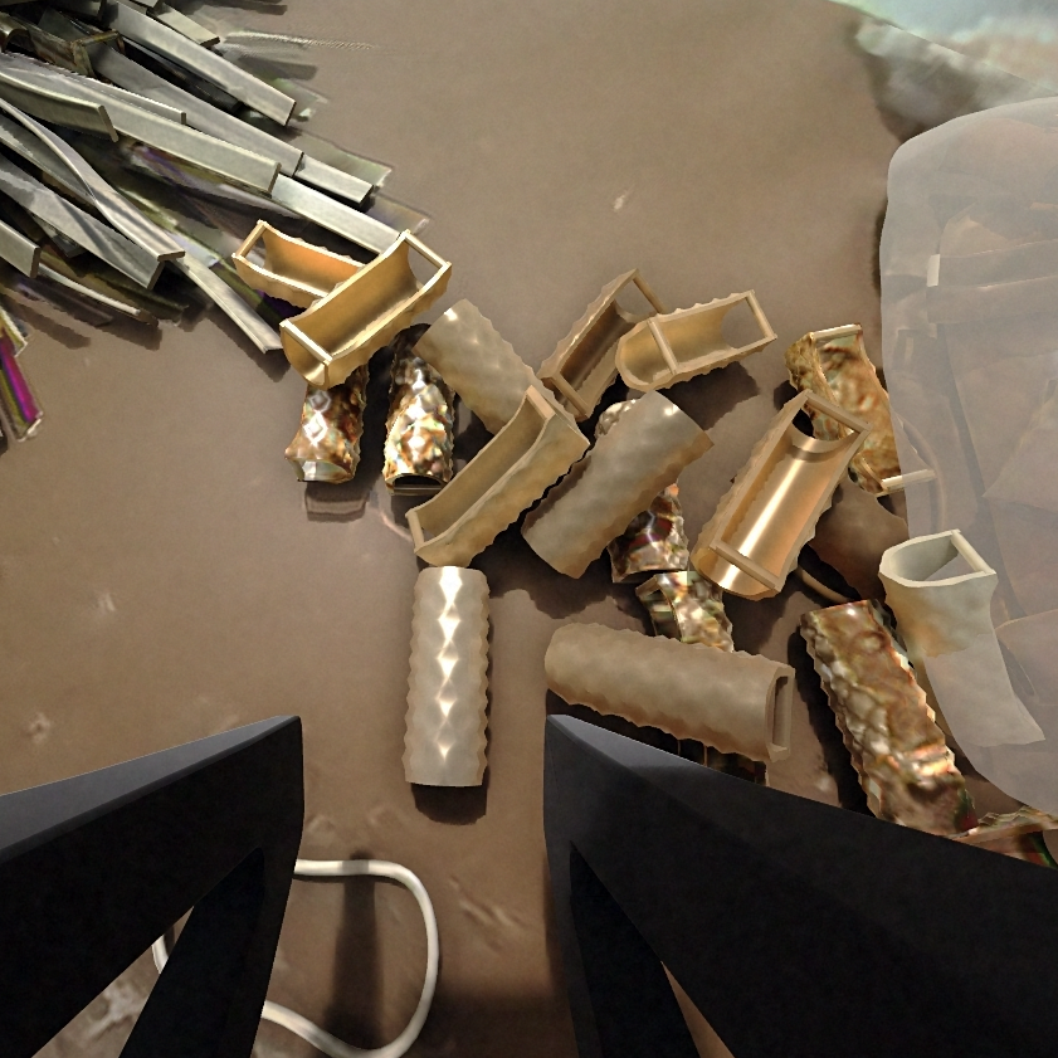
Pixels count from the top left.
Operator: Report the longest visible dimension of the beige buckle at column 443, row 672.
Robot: ~34 millimeters
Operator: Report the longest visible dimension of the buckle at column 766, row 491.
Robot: ~36 millimeters
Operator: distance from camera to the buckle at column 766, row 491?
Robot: ~104 millimeters
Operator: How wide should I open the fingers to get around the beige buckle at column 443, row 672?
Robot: ~13 millimeters
